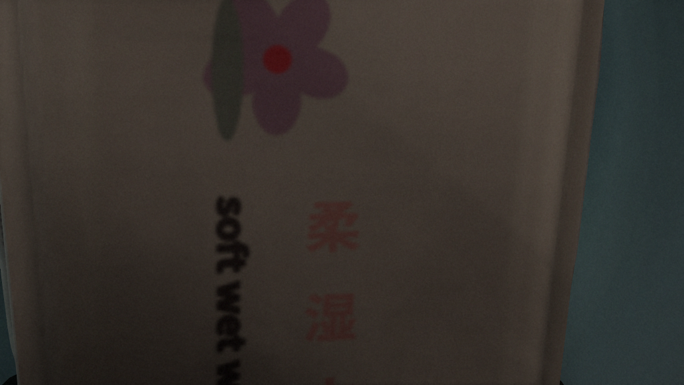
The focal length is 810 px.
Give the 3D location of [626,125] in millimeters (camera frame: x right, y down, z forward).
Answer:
(65, -15, 183)

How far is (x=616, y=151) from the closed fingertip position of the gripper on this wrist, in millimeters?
90

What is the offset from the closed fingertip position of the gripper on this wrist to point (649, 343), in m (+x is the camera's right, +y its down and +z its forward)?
(0.074, -0.006, 0.021)

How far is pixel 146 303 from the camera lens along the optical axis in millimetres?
95

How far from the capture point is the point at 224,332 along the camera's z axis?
98 mm

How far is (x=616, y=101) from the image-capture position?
0.183m

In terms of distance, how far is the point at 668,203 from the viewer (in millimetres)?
177

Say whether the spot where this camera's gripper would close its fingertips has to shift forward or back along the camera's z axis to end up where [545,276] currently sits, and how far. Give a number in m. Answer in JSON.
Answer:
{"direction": "back", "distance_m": 0.047}

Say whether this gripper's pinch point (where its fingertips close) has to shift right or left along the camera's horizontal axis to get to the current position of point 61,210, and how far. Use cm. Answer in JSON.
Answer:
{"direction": "left", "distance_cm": 2.4}

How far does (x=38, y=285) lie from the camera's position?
0.306 feet

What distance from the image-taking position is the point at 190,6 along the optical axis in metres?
0.089

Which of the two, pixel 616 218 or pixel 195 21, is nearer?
pixel 195 21

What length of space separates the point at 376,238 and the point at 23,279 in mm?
42

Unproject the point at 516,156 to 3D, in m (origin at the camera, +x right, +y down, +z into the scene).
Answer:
(0.022, -0.005, 0.102)

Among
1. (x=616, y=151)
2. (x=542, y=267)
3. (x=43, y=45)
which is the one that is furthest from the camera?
(x=616, y=151)

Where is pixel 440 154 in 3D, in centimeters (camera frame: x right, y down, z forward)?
(1.2, -0.5, 9.9)

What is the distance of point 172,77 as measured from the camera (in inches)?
3.54

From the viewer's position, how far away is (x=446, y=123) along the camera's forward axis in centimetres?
9.9

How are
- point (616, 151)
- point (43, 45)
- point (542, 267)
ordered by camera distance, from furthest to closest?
point (616, 151), point (542, 267), point (43, 45)

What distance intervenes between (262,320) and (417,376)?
23 mm

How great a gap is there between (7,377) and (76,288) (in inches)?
3.34

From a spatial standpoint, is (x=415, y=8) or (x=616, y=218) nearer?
(x=415, y=8)

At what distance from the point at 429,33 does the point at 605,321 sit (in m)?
0.112

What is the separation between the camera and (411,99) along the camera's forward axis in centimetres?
9.7

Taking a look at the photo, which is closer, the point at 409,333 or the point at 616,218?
the point at 409,333

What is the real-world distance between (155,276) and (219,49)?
27 mm
